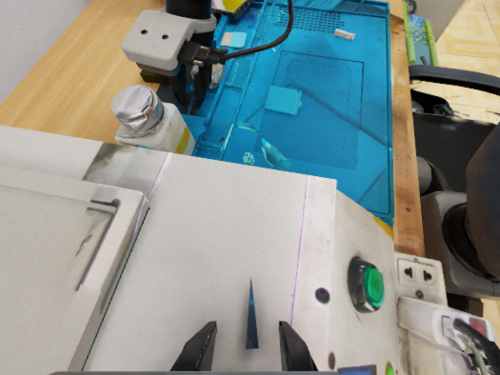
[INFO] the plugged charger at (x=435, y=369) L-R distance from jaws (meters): 0.13 to the right
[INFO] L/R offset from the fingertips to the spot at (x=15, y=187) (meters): 0.15 to the left
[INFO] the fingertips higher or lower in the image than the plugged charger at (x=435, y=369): higher
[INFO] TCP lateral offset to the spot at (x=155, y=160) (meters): 0.07 to the left
